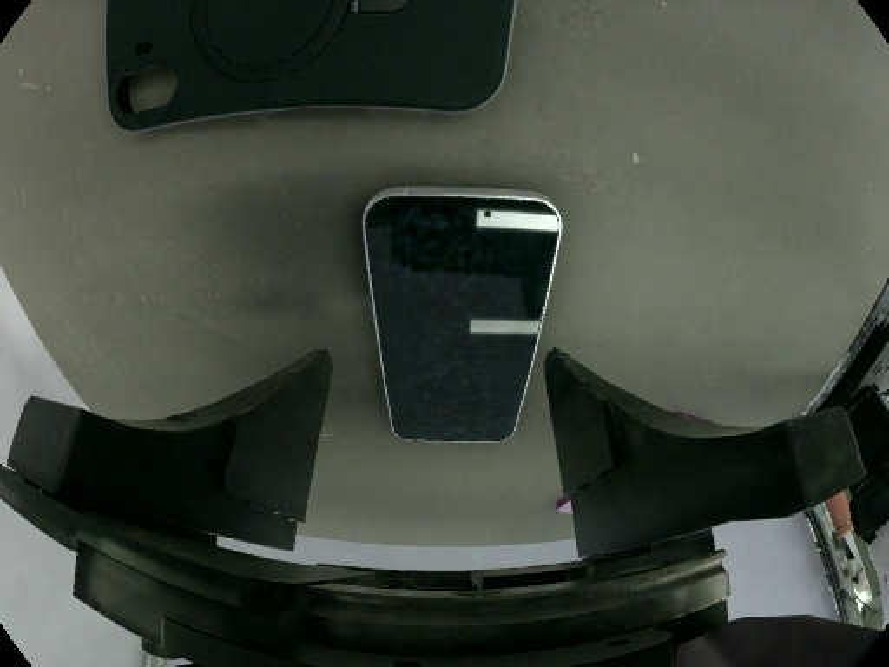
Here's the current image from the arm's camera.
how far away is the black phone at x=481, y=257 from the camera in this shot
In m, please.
0.131 metres
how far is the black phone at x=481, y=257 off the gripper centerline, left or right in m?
0.017 metres right
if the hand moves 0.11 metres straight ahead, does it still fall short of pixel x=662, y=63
nope
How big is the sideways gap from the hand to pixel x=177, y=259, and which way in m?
0.124 metres left
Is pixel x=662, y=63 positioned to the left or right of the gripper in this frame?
right
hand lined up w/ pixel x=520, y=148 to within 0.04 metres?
nope
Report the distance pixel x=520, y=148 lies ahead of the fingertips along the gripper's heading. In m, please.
0.042 metres
